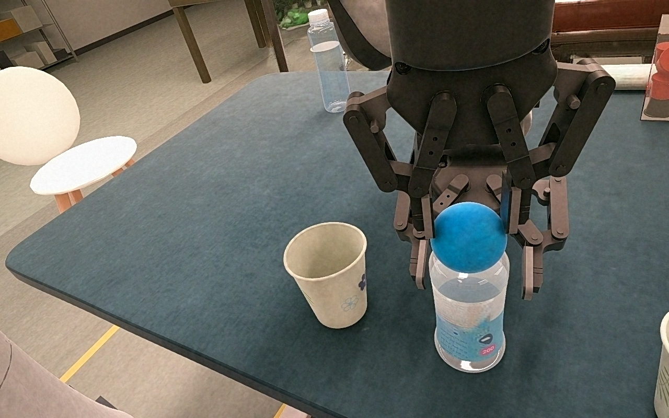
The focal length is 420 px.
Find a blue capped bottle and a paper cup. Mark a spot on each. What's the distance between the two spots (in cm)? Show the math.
Blue capped bottle: at (468, 299), depth ≈ 28.7 cm
Paper cup: at (320, 265), depth ≈ 42.7 cm
Difference across the image ≈ 10.6 cm
Depth difference = 42.7 − 28.7 = 14.0 cm
Total distance = √(difference across the image² + depth difference²) = √(10.6² + 14.0²) = 17.6 cm
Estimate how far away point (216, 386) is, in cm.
125.4
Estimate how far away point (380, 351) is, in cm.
37.6
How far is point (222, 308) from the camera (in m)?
0.459
